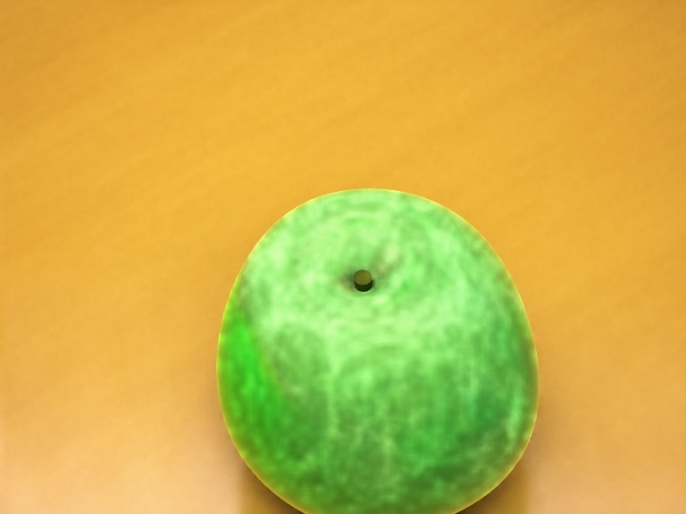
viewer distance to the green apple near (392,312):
36 centimeters
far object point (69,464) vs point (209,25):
point (209,25)
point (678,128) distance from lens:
48 centimeters
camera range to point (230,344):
38 centimeters
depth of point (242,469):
42 centimeters
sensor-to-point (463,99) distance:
50 centimeters
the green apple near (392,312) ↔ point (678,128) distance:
16 centimeters
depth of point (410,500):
37 centimeters
